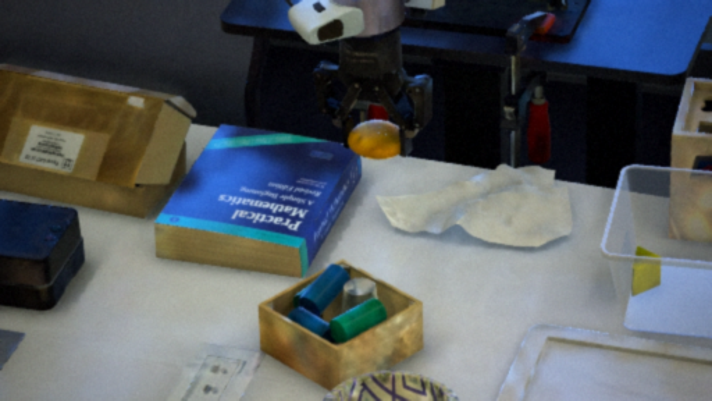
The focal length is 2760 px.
distance camera to the brown cardboard box @ (66, 162) - 3.37 meters
the green cylinder @ (366, 312) camera range - 3.03 meters
the orange disc @ (380, 134) camera depth - 3.25 meters
est. distance the blue book @ (242, 195) to the surface at (238, 106) - 0.45 meters
the blue book @ (242, 195) depth - 3.30 meters
